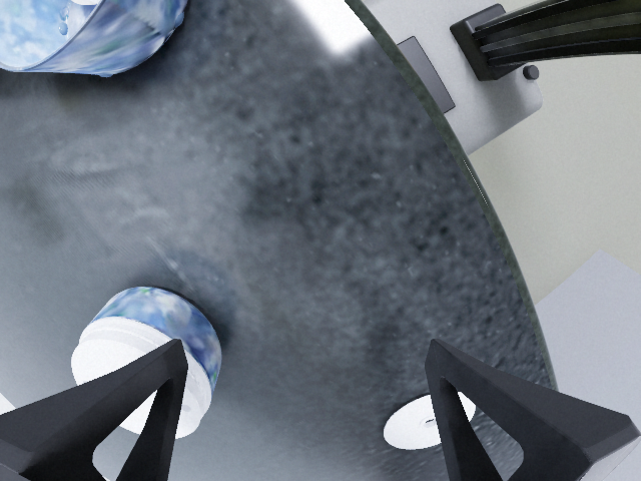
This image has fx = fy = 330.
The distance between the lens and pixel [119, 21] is 4 inches.
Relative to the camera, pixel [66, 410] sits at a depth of 2 inches.
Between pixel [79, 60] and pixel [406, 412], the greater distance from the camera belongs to pixel [406, 412].
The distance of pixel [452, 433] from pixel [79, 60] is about 8 inches.
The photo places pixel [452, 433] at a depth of 3 inches.
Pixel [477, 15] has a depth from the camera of 22 inches.
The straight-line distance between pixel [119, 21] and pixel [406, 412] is 12 inches.
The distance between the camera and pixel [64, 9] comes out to 5 inches.
